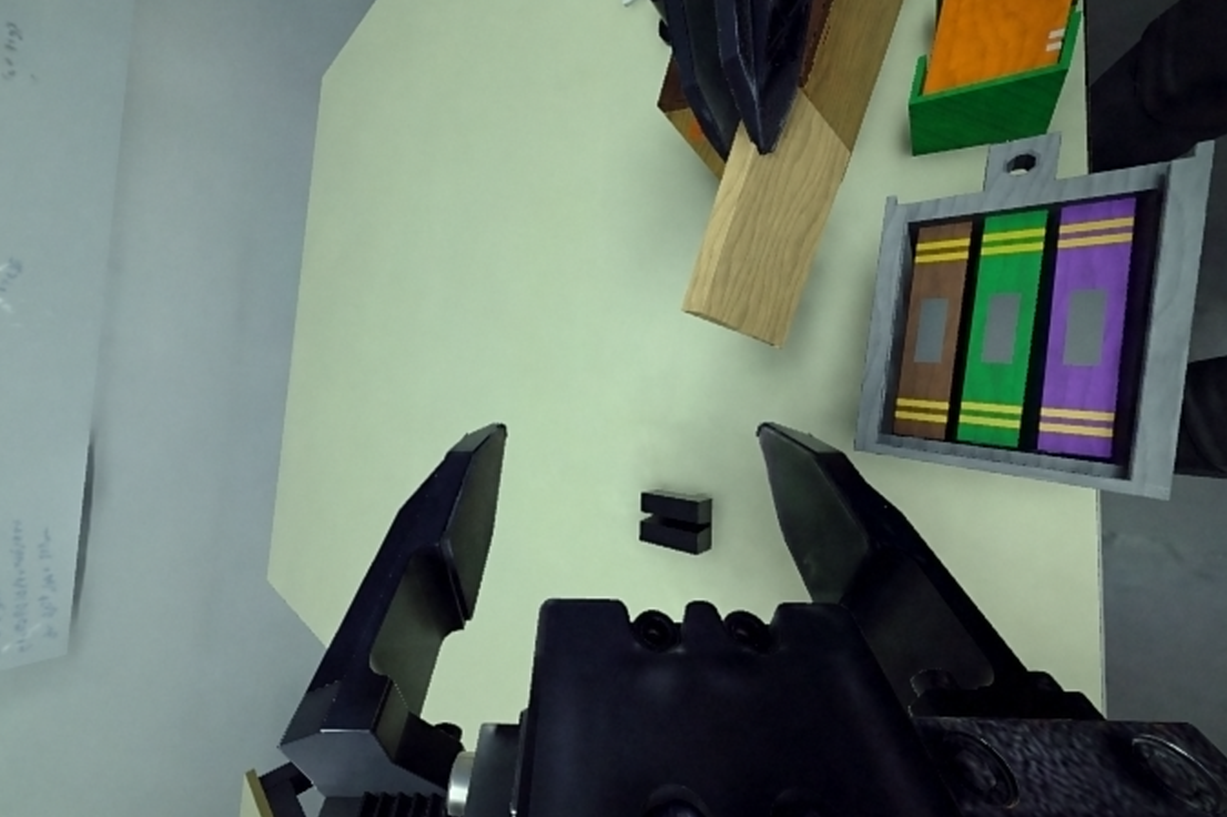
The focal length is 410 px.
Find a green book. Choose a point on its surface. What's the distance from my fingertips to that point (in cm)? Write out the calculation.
Where the fingertips would meet: pixel (638, 427), depth ≈ 12.4 cm
Green book: pixel (994, 375), depth ≈ 14.9 cm
Ahead = object depth - fingertip depth = 14.9 - 12.4 = 2.5 cm
Right of the fingertips ≈ 13.2 cm
Down from the fingertips ≈ -1.6 cm
Distance = sqrt(ahead^2 + right^2 + down^2) = sqrt(2.5^2 + 13.2^2 + (-1.6)^2) = 13.5 cm
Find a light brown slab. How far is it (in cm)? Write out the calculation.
Location: (752, 282)
Edges: (731, 329), (808, 98)
Apparent span = sqrt((808 - 731)^2 + (329 - 98)^2) = 243 px
True span ≈ 8.1 cm
Depth = focal length * true span / apparent span = 410 * 8.1 / 243 = 13.7 cm
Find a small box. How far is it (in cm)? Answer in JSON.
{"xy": [1036, 90], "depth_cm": 17.1}
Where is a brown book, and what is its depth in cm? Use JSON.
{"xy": [911, 419], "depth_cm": 16.3}
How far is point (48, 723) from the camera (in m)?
0.975
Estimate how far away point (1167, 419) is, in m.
0.116
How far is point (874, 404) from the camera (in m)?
0.160
